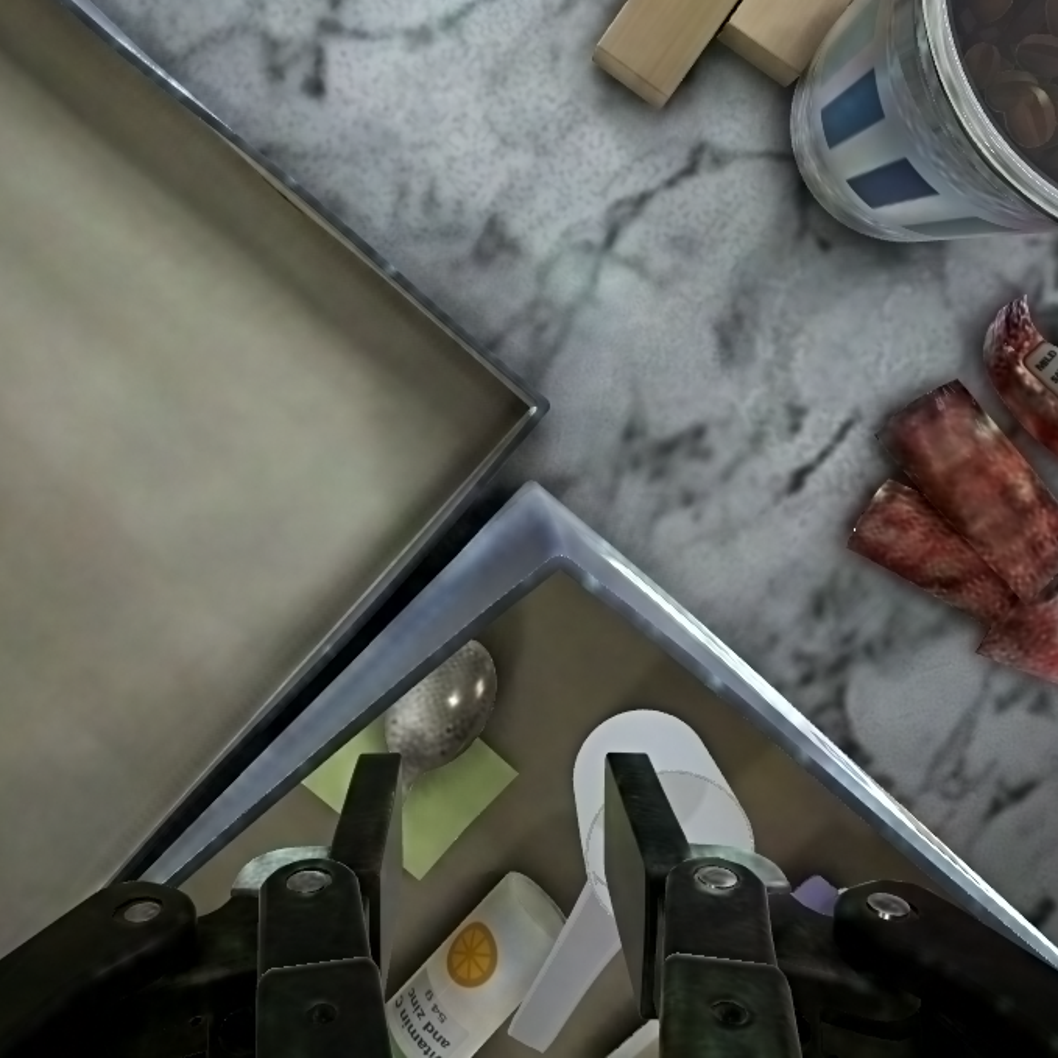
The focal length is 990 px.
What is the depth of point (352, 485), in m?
0.305
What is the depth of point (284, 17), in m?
0.292
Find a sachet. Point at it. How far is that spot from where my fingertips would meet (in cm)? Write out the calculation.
Where the fingertips would meet: pixel (501, 807), depth ≈ 16.4 cm
Sachet: pixel (929, 427), depth ≈ 29.7 cm
Ahead = object depth - fingertip depth = 29.7 - 16.4 = 13.3 cm
Right of the fingertips ≈ 13.2 cm
Down from the fingertips ≈ -6.7 cm
Straight-line distance = √(ahead² + right² + down²) = √(13.3² + 13.2² + (-6.7)²) = 19.9 cm
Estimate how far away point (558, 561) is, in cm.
19.0
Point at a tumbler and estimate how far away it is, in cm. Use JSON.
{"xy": [864, 116], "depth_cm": 22.8}
